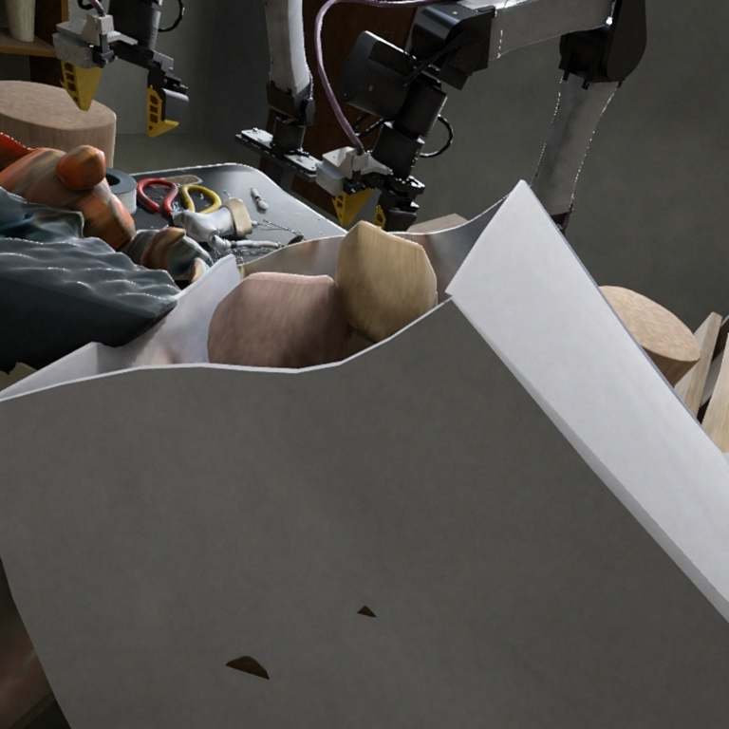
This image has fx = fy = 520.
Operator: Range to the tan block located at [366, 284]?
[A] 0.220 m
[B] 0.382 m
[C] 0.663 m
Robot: B
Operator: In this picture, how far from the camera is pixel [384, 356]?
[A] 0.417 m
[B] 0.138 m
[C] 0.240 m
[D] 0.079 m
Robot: C
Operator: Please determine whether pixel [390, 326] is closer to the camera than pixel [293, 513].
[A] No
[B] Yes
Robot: A
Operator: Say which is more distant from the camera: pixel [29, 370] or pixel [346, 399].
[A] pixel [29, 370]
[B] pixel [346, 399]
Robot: A
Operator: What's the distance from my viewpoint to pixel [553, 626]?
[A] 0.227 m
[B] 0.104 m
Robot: A
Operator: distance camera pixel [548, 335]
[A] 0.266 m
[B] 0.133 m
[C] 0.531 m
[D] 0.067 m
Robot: A
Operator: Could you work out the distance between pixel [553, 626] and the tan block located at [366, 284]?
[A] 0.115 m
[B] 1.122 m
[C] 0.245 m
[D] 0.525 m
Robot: C
